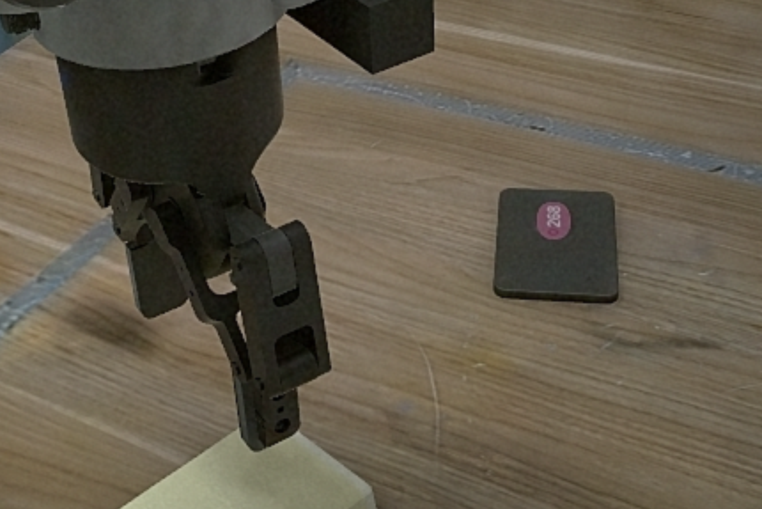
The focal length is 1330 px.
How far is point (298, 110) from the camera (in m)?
0.904
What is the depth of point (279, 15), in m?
0.421
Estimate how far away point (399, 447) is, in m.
0.638
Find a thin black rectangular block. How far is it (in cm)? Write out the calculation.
Location: (571, 250)
Endpoints: (496, 242), (616, 248)
Span in the image = √((616 - 496)² + (248 - 242)²) = 120 px
Actual span ≈ 6.5 cm
Distance = focal length · actual span / span in the image = 1330 · 6.5 / 120 = 72.0 cm
